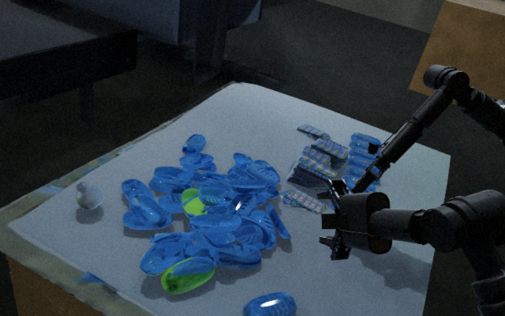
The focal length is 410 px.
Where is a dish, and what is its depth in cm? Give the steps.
Position in the image: (165, 255)
Endpoints: (153, 245), (171, 264)
Span in the image = sqrt((171 - 153)^2 + (264 - 245)^2) = 26 px
Actual span: about 5.6 cm
Depth = focal length * actual span / span in the image = 410 * 5.6 / 26 = 88.3 cm
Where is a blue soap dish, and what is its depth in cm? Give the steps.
Position in the image: (282, 228)
Endpoints: (267, 205), (287, 238)
Span in the image = sqrt((287 - 267)^2 + (238 - 205)^2) = 39 px
Actual span: about 9.9 cm
Depth = focal length * actual span / span in the image = 410 * 9.9 / 39 = 104.1 cm
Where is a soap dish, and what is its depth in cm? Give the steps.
Position in the image: (205, 269)
Endpoints: (163, 287), (212, 262)
Span in the image = sqrt((212 - 163)^2 + (287 - 262)^2) = 55 px
Actual span: about 10.9 cm
Depth = focal length * actual span / span in the image = 410 * 10.9 / 55 = 81.3 cm
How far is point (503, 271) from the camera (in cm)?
48.2
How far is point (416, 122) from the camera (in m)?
0.953
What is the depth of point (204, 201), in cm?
95.5
